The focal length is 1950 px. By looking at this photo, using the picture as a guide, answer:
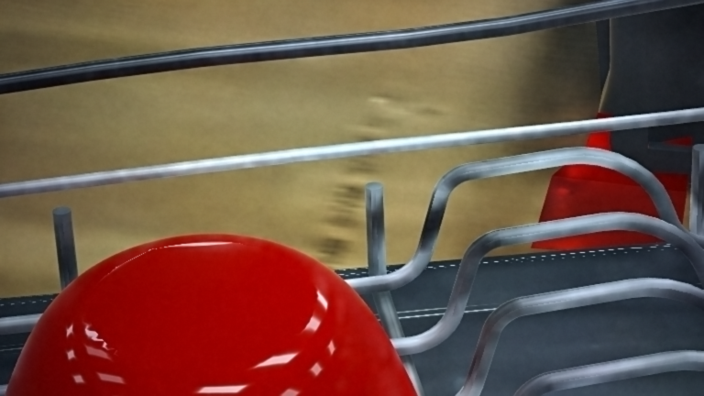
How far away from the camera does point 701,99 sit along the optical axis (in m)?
0.644

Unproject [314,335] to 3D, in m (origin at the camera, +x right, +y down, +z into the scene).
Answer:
(-0.008, 0.029, 0.419)

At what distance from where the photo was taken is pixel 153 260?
1.453 ft

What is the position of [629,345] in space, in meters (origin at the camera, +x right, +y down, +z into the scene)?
(0.077, 0.041, 0.539)

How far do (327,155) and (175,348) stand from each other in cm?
12.3

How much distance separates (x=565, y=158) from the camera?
0.517 m

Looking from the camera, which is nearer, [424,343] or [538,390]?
[538,390]

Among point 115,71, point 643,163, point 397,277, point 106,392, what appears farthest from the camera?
point 643,163

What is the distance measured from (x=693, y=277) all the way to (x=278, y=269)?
16.9 centimetres

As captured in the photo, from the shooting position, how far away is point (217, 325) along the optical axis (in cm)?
42.1

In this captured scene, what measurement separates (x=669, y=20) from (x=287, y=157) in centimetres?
16.9

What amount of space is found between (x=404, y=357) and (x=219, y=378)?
0.357ft

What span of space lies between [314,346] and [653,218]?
118 mm

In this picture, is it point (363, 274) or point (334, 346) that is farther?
point (363, 274)

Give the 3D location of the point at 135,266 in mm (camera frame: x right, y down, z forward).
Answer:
(-49, 15, 441)

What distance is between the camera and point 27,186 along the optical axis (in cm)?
51.5

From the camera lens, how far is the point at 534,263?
554mm

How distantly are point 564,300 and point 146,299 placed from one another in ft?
0.333

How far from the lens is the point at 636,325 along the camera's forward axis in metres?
0.547

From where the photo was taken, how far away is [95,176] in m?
0.517

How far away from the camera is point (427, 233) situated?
1.715ft

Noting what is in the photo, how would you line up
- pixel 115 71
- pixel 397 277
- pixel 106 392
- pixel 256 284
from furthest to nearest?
pixel 397 277 → pixel 115 71 → pixel 256 284 → pixel 106 392
